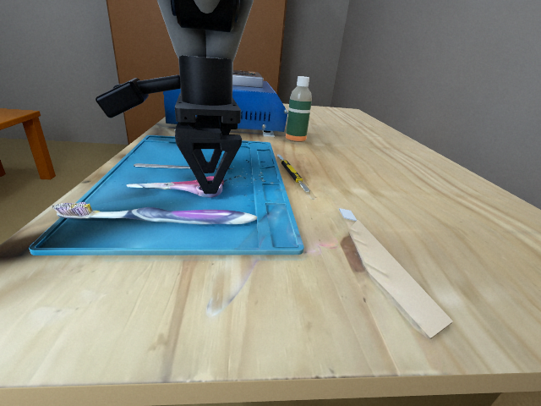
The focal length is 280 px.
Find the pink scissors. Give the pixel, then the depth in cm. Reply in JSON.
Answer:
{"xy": [172, 185], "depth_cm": 36.5}

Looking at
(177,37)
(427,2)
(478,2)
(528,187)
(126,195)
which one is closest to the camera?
(177,37)

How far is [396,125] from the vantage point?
1.661 metres

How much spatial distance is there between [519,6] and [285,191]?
3.857ft

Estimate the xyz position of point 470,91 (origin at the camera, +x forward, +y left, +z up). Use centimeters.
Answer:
(113.8, -80.0, 44.5)

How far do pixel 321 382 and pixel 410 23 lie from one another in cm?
190.1

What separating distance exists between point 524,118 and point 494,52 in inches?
11.88

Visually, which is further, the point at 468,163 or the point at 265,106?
the point at 468,163

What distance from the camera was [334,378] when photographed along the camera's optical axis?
0.571 ft

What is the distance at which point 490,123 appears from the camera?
104.3cm

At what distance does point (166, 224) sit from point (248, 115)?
0.398 metres

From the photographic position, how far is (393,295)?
23.6 cm

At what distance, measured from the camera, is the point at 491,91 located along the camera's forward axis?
1.043 m

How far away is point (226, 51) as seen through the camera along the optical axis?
287 mm

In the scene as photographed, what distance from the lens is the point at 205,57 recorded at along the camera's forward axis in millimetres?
291

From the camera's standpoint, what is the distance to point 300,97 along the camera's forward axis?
576mm

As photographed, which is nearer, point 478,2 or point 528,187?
point 528,187

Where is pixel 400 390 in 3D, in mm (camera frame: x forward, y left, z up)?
(186, -85, -122)
